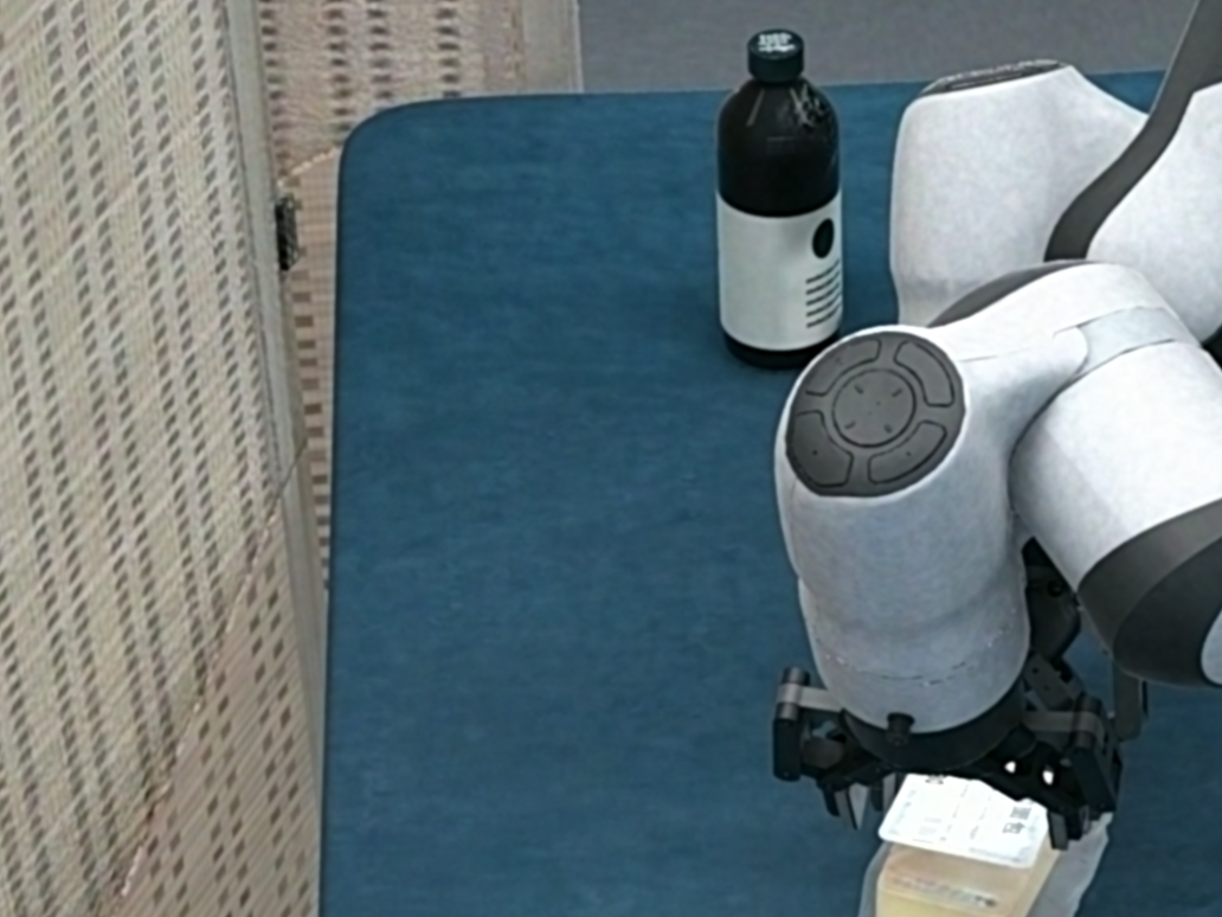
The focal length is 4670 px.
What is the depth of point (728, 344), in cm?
251.3
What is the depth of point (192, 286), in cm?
234.3
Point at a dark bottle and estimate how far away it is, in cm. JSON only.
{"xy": [759, 233], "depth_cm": 245.2}
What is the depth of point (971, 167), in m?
2.010
